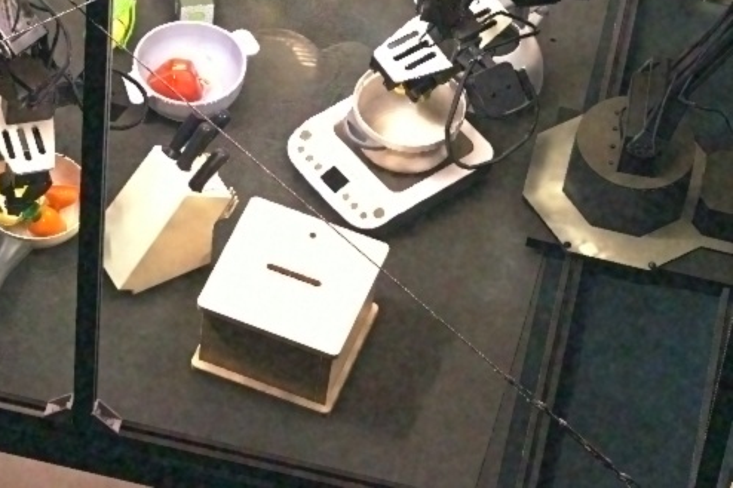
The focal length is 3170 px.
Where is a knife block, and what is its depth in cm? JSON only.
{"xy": [143, 232], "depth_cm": 317.3}
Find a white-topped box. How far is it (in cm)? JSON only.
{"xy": [306, 294], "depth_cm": 309.6}
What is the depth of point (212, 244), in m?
3.267
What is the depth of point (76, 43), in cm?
342.7
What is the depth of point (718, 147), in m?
3.359
